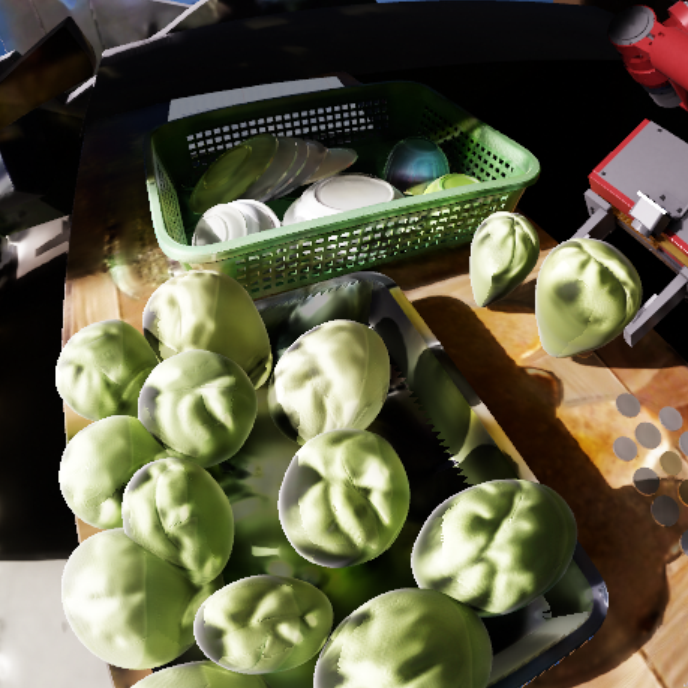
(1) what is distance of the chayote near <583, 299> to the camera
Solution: 12 in
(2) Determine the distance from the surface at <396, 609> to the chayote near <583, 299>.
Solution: 9 in
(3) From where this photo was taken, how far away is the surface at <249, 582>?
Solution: 8 in
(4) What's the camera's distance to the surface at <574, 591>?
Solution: 10 in
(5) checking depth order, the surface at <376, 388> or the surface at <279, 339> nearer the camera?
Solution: the surface at <376, 388>
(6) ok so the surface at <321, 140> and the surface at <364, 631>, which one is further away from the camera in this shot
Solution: the surface at <321, 140>
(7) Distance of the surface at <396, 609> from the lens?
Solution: 8 in
